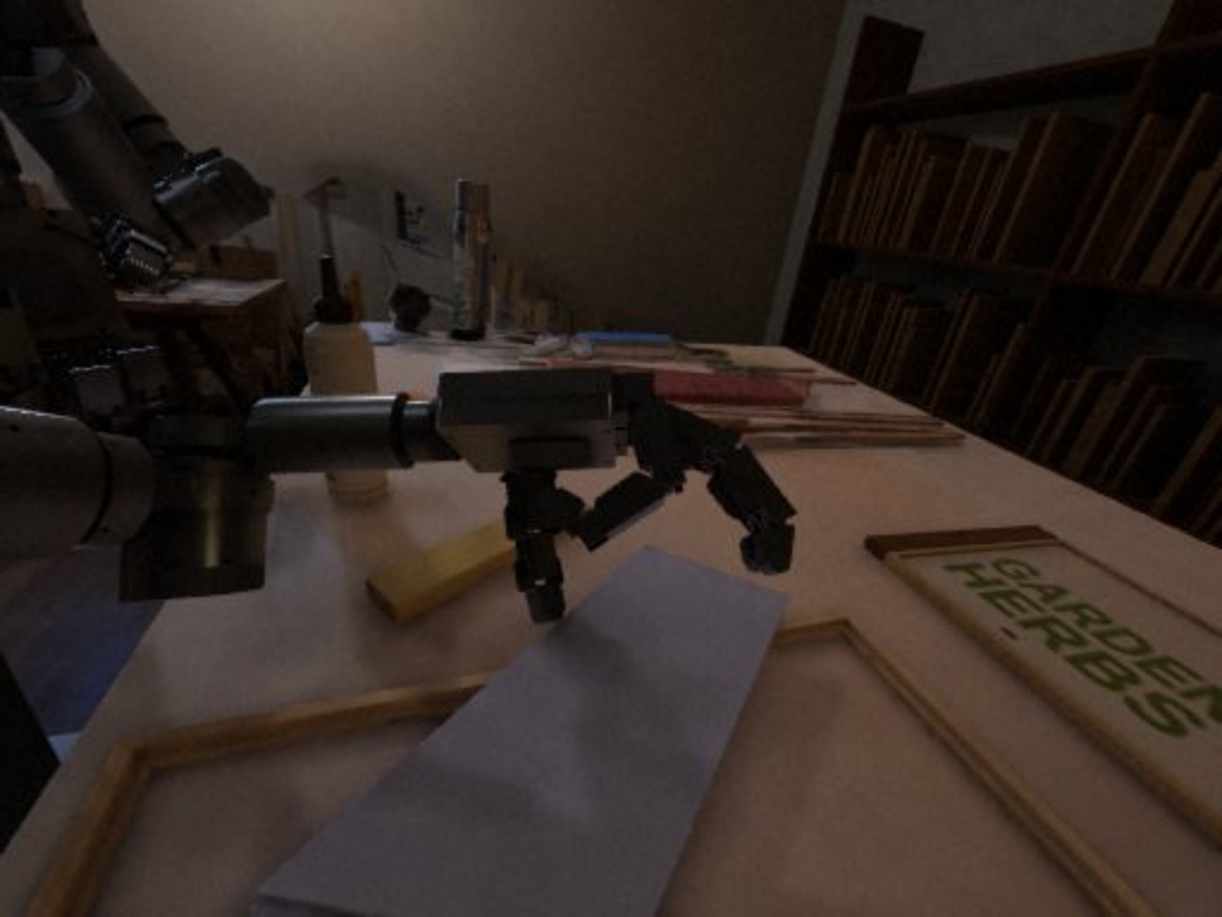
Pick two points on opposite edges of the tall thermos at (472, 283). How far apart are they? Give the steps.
True size ≈ 24.8 cm
Opposite edges: (472, 219), (472, 341)
Size in the image = 341 − 219 = 122 px
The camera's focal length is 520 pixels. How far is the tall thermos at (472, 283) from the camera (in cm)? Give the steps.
Distance = focal length × true size ÷ size in the image = 520 × 24.8 ÷ 122 = 105.7 cm
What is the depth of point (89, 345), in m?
0.433
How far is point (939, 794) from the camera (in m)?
0.335
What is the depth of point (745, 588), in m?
0.435
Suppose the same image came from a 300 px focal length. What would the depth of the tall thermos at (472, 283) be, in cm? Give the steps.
Distance = focal length × true size ÷ size in the image = 300 × 24.8 ÷ 122 = 61.0 cm
